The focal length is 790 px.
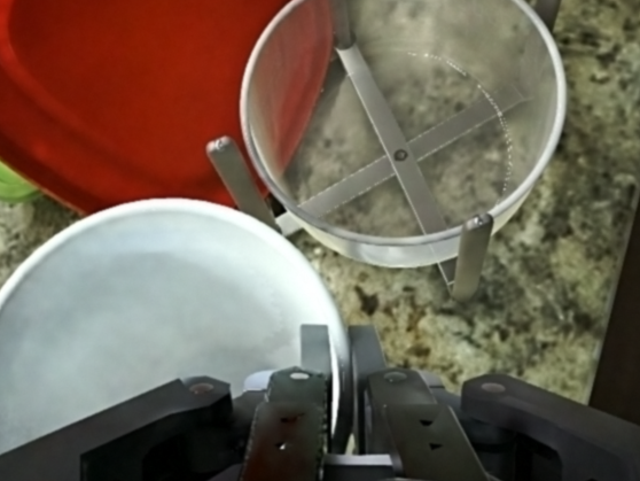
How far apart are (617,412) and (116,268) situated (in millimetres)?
1066

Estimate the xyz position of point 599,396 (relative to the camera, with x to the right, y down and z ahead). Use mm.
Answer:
(406, 227, 1152)

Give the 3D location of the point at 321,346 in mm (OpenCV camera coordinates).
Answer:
(0, 25, 183)

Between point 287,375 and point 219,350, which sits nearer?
point 287,375

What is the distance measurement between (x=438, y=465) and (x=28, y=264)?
4.93 inches

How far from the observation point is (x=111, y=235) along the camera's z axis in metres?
0.207

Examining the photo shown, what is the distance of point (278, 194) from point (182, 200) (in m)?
0.088

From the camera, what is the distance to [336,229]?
0.912ft

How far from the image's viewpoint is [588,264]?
333 millimetres

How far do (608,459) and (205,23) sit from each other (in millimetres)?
245

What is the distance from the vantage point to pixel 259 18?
337 millimetres

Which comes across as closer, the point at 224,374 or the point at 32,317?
the point at 32,317

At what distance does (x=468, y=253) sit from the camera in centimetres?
26.4

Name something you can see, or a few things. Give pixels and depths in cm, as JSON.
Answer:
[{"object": "clear bowl", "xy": [385, 78], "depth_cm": 35.7}]

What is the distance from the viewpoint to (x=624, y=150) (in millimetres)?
346

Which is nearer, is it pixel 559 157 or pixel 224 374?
pixel 224 374

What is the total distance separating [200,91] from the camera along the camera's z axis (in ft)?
1.045

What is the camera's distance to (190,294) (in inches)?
9.93
